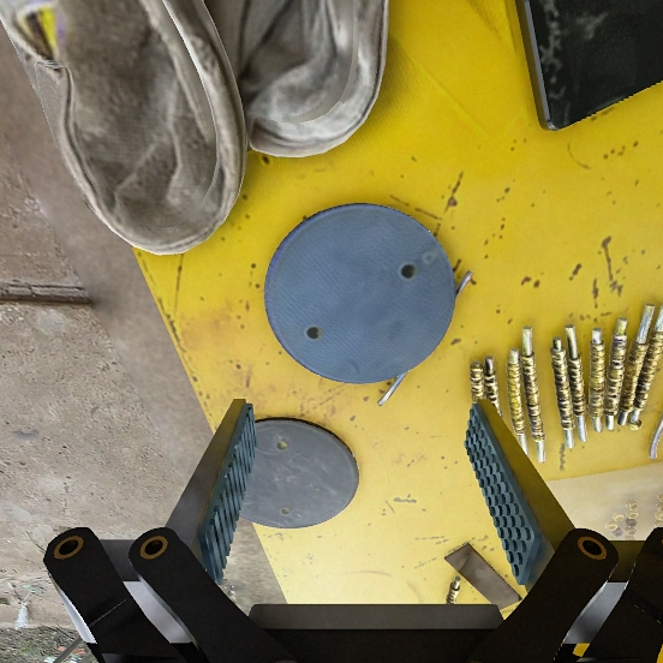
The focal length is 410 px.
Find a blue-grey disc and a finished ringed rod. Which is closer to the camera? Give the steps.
Blue-grey disc: pixel (395, 306), depth ≈ 19.0 cm
Finished ringed rod: pixel (611, 388), depth ≈ 21.1 cm
Depths: 19.0 < 21.1
Closer to the camera: blue-grey disc
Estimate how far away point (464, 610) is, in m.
0.090
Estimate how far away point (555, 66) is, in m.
0.144
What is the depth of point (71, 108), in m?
0.150
